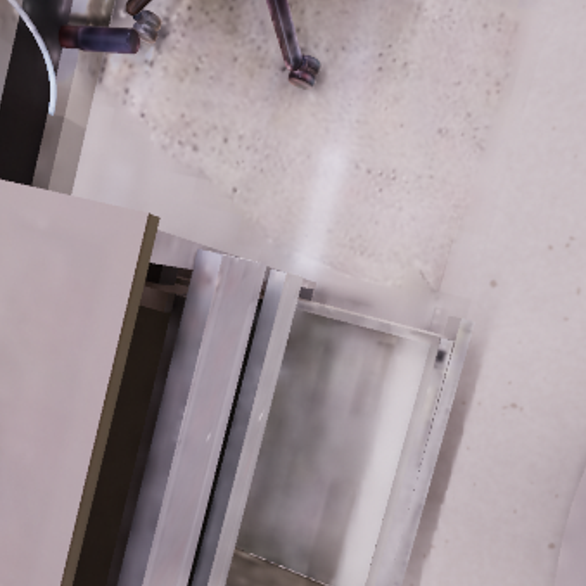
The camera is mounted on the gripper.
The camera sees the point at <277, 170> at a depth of 112.3 centimeters.
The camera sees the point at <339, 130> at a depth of 110.2 centimeters.
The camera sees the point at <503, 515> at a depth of 103.8 centimeters.
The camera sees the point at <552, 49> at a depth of 104.0 centimeters.
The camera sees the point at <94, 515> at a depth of 49.1 centimeters.
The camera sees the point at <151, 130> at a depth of 117.4 centimeters.
